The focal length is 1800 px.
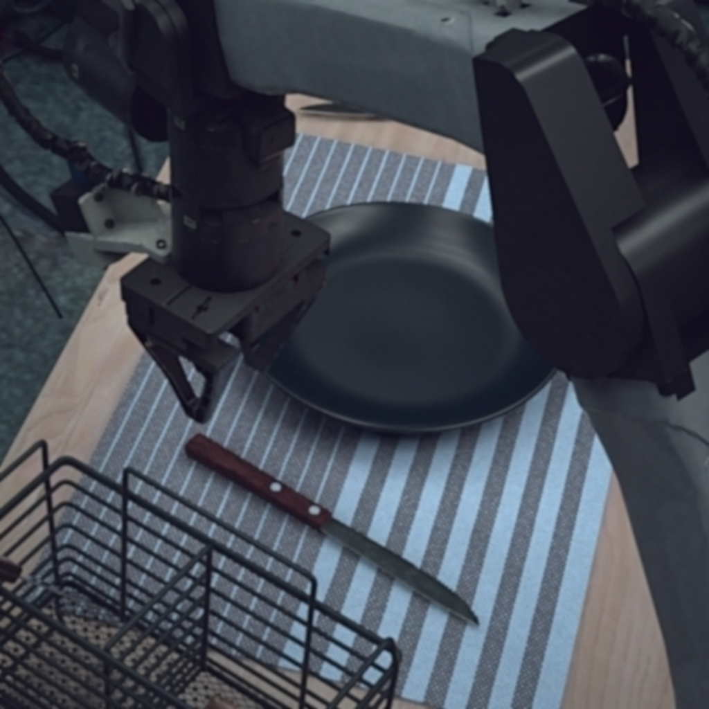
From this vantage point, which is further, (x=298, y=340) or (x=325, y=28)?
(x=298, y=340)

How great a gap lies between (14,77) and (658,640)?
1.678 metres

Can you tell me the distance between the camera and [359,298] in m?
1.150

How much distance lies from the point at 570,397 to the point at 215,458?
227 millimetres

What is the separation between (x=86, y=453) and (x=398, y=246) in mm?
260

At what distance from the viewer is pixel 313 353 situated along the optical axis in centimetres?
111.1

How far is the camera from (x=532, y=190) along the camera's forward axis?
643 millimetres

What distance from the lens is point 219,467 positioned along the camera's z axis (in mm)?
1042

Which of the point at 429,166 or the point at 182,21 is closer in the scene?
the point at 182,21

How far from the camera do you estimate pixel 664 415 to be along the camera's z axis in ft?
2.184

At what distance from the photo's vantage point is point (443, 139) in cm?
129.6

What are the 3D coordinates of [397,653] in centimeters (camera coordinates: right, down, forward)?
(1.9, 13.4, 80.3)

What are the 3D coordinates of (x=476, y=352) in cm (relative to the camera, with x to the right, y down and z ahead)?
(7.6, -0.2, 112.1)

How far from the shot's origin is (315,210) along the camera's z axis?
4.025ft

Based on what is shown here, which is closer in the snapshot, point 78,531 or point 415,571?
point 78,531

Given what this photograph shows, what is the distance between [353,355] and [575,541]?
186 millimetres

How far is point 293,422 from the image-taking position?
1083 mm
